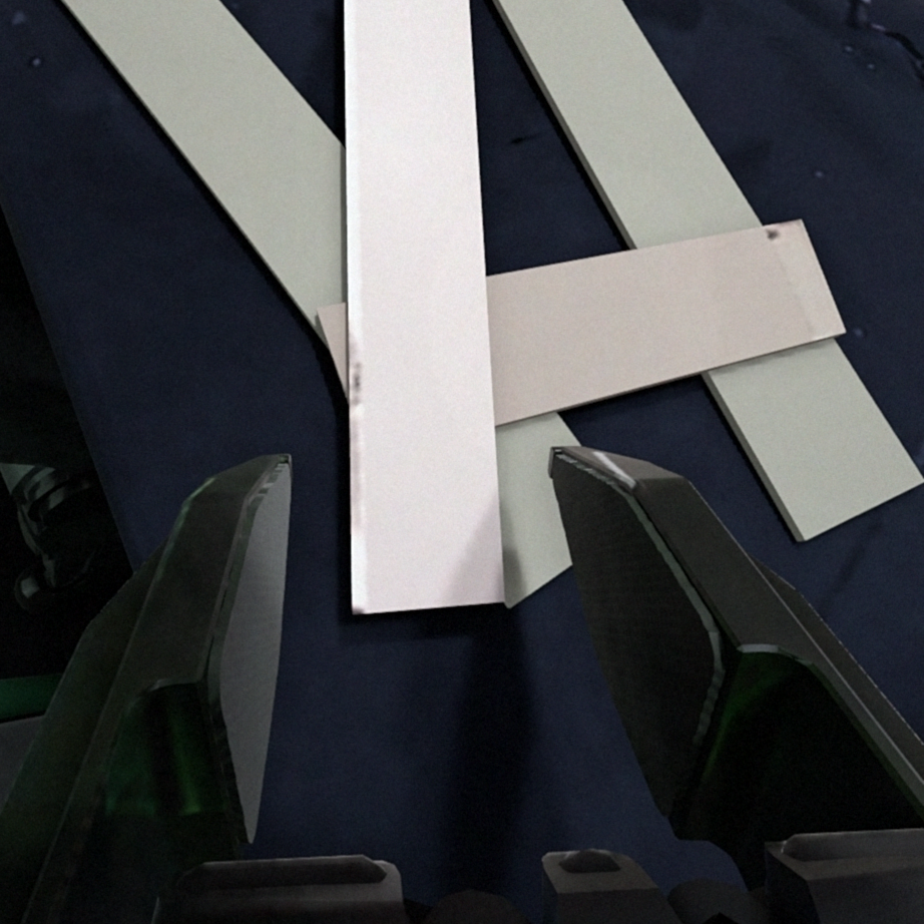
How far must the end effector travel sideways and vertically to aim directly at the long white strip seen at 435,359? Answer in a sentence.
Translate 0.4 cm right and 0.8 cm up.
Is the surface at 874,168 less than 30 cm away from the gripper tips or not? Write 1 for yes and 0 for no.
1
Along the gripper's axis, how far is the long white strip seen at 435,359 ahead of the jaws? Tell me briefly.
Roughly 2.8 cm.
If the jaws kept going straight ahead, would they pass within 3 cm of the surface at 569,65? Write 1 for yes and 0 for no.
0
